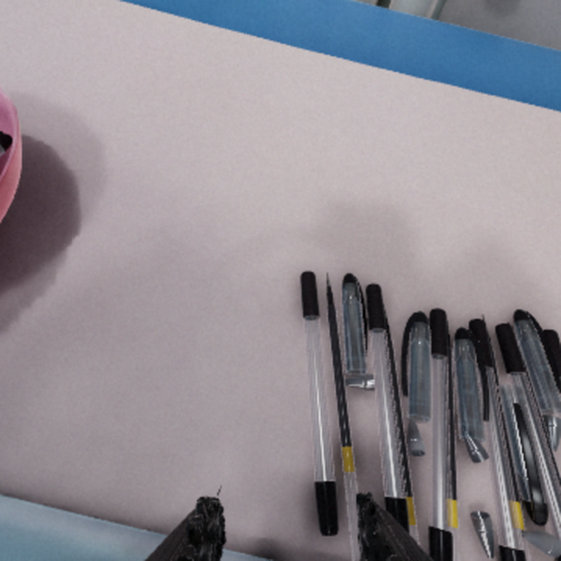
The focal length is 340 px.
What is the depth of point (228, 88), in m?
0.311
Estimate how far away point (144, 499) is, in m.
0.145
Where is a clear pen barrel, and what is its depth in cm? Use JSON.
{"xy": [308, 278], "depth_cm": 20.2}
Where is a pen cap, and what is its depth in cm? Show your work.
Position in the image: (416, 402)
Edge pixels: (414, 312), (416, 420)
Span in the image = √((416 - 414)² + (420 - 312)²) = 108 px
True span ≈ 5.7 cm
Distance from the camera = focal length · true span / span in the image = 340 · 5.7 / 108 = 17.9 cm
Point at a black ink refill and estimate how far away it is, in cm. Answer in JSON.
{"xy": [452, 468], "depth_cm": 16.1}
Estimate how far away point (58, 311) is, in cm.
18.2
